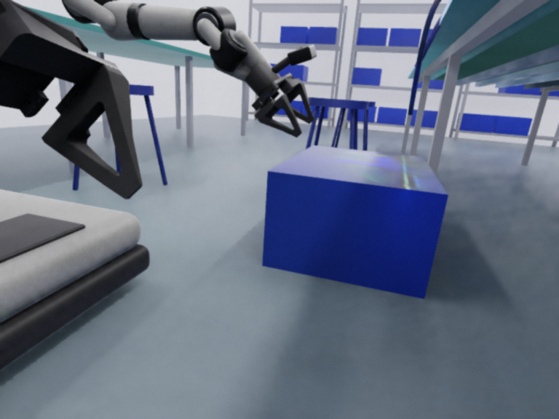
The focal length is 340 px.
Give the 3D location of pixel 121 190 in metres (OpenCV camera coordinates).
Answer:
(-0.098, -0.012, 0.214)

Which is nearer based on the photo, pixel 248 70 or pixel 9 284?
pixel 9 284

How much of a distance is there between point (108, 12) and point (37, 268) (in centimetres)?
48.9

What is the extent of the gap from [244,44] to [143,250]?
1.671ft

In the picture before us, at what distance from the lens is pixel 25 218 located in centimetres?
69.0

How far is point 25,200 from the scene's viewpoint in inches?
31.97

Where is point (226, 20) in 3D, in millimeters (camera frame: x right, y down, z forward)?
(-95, -341, 622)

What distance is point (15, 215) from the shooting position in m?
0.719

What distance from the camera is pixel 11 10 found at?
0.547 feet

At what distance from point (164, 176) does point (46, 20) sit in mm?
1599

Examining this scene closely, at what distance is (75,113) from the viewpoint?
22.0cm

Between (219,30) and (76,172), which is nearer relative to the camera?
(219,30)

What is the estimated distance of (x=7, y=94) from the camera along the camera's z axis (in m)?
0.213

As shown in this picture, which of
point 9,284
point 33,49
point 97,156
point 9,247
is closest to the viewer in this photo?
point 33,49

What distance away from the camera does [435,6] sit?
2.874 ft

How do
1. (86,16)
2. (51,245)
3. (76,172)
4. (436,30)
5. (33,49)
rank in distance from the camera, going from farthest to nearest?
(76,172) > (436,30) > (86,16) > (51,245) > (33,49)

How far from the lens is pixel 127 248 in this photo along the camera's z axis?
0.766 metres

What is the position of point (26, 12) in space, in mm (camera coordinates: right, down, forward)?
(-131, -102, 178)

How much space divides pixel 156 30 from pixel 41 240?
43.8 centimetres

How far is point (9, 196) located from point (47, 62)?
838 mm

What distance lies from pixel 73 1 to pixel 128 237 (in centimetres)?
47.0

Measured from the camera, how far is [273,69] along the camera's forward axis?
0.644 metres

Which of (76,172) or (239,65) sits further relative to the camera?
(76,172)
